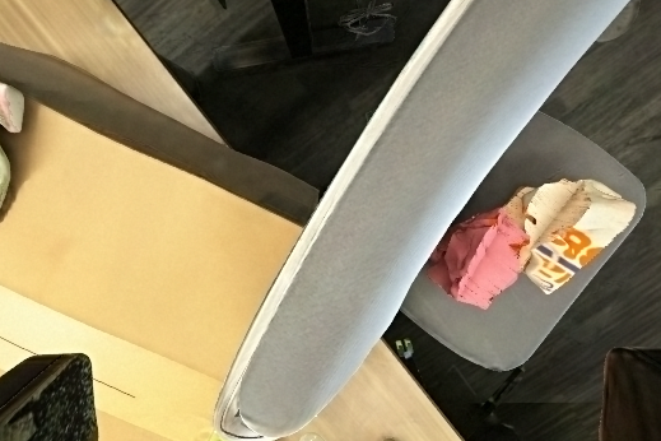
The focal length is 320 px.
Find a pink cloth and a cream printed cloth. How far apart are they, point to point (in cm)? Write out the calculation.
Pink cloth: at (459, 267), depth ≈ 53.4 cm
Cream printed cloth: at (581, 208), depth ≈ 52.4 cm
Difference in the image plane ≈ 22.2 cm
Depth difference = 53.4 - 52.4 = 1.0 cm
Distance = √(difference in the image plane² + depth difference²) = √(22.2² + 1.0²) = 22.2 cm
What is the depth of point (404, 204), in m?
0.16
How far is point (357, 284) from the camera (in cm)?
16.7
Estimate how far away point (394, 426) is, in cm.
55.5
